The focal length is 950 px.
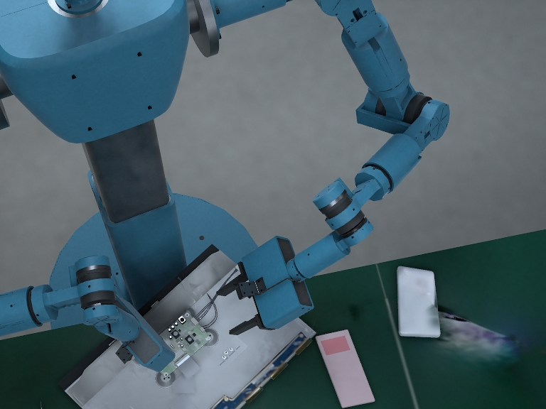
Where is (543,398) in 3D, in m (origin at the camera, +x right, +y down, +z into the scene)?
(0.516, 0.371, 1.805)

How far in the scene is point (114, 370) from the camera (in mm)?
1811

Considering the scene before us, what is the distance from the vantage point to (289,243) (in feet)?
5.596

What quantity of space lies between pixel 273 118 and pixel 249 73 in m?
0.185

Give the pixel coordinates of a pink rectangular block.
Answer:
(347, 383)

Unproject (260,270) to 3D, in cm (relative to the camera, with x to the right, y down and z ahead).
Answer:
(-2.2, 11.8, 168.3)

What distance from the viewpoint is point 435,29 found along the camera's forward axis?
10.222 feet

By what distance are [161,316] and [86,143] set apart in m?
0.433

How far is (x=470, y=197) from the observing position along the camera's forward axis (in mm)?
2835

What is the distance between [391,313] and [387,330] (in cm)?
3.7

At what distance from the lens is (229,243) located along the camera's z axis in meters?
2.443

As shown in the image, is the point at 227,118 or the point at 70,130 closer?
the point at 70,130

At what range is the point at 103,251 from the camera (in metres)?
2.429

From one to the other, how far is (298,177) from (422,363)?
1117 millimetres

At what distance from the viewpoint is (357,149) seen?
290.6 cm

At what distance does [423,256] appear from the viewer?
6.354 ft

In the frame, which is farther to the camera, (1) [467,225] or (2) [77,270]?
(1) [467,225]

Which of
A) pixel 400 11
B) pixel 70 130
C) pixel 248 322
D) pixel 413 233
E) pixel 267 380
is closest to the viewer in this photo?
pixel 70 130
